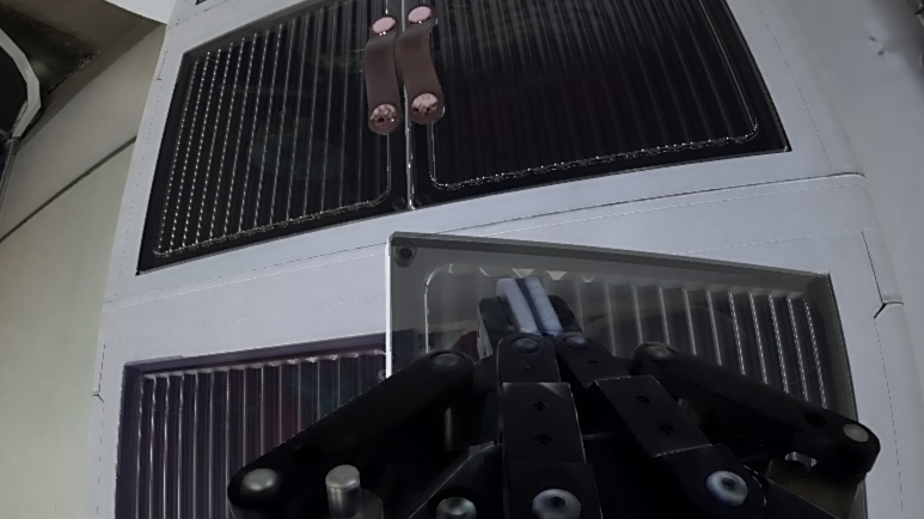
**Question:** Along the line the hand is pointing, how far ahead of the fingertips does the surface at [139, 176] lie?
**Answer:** around 251 mm

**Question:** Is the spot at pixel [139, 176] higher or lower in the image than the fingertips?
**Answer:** higher

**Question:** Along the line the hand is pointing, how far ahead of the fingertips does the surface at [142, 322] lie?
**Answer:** around 159 mm

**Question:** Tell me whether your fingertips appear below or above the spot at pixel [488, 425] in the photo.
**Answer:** above

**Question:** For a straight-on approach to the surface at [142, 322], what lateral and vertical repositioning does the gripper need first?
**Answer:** left by 194 mm, down by 79 mm

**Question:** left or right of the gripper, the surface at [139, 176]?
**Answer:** left

